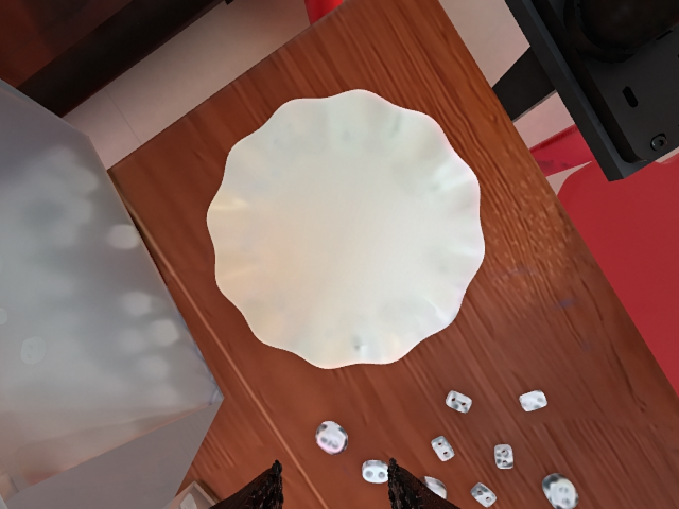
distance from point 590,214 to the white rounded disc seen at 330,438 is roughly 38.3 centimetres
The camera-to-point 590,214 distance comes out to 32.7 centimetres.
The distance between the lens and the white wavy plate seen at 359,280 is 21.0 centimetres.
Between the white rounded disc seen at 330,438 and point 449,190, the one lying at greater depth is the white rounded disc seen at 330,438.
